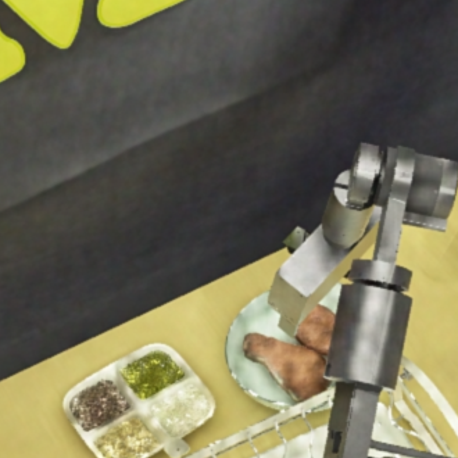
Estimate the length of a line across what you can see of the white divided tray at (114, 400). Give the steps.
True size ≈ 16.4 cm
Edges: (88, 447), (196, 375)
Size in the image = √((196 − 88)² + (447 − 375)²) = 130 px
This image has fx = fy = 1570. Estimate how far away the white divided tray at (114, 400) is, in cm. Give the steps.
Depth = focal length × true size / size in the image = 1570 × 16.4 / 130 = 198.1 cm
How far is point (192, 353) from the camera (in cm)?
204.1
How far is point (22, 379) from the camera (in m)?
2.045
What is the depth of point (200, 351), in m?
2.041
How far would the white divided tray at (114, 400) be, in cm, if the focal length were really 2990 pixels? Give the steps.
Depth = focal length × true size / size in the image = 2990 × 16.4 / 130 = 377.2 cm
